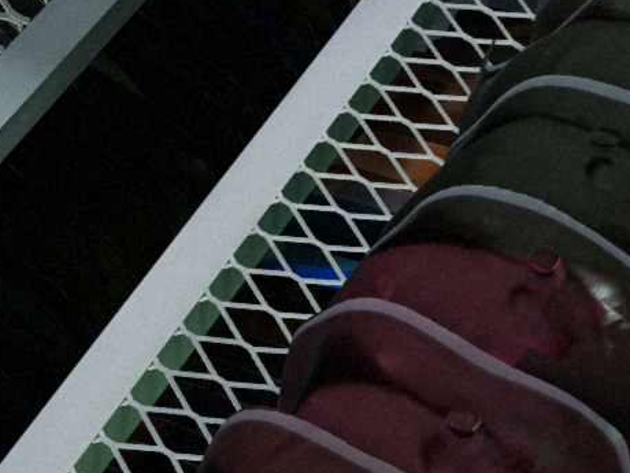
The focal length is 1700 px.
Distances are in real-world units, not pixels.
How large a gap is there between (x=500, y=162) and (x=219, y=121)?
0.424 m

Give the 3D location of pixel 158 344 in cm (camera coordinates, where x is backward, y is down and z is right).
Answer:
(-90.8, 5.8, -8.4)

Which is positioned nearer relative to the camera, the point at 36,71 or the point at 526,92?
the point at 526,92

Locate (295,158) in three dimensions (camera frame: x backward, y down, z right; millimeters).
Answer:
(-974, -45, -11)

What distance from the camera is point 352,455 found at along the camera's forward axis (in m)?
0.763

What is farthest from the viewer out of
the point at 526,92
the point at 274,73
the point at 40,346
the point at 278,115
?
the point at 274,73

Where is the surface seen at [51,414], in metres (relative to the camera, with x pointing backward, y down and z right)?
(-0.884, 0.093, -0.137)

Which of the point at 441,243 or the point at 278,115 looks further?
the point at 278,115

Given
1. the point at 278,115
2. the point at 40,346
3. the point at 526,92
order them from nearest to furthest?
the point at 526,92
the point at 278,115
the point at 40,346

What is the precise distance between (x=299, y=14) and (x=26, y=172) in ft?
0.832

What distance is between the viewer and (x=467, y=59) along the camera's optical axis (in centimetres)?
131.7

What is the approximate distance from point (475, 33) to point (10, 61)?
0.437 meters

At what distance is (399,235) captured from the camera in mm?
855

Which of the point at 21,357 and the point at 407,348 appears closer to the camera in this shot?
the point at 407,348

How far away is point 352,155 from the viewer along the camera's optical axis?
1.278 meters

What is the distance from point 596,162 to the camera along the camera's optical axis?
854mm

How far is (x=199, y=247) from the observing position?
0.940 metres

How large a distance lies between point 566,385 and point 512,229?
0.082 meters

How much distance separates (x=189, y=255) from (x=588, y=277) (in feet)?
0.760

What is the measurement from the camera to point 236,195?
95.9cm

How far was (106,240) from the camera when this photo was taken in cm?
121.5

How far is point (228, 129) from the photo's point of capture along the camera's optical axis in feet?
4.163

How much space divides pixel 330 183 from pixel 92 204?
0.174 meters
